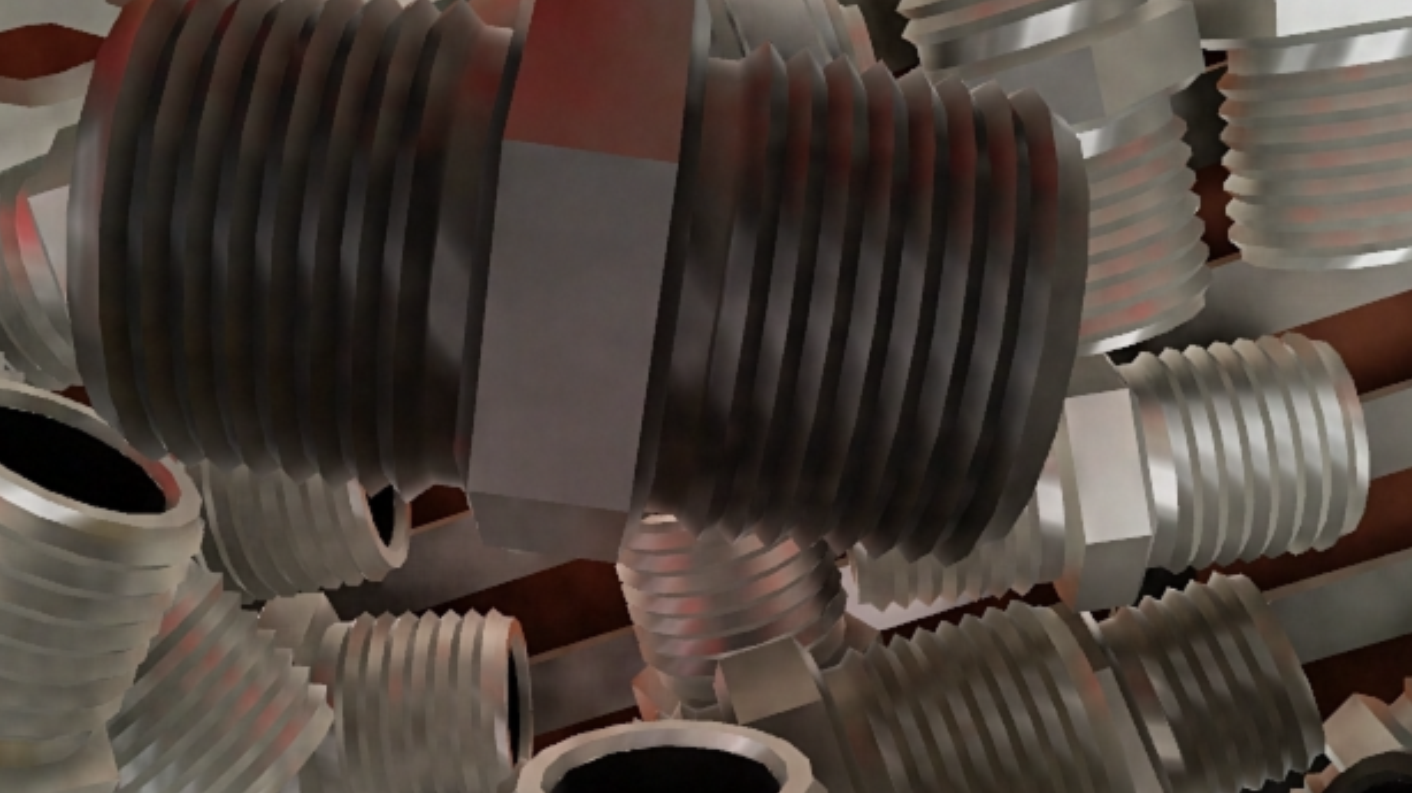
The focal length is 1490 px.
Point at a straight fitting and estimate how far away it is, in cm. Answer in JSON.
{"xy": [401, 325], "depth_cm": 6.7}
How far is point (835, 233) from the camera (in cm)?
6.7
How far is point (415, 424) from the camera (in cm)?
7.1
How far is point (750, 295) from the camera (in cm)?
6.6
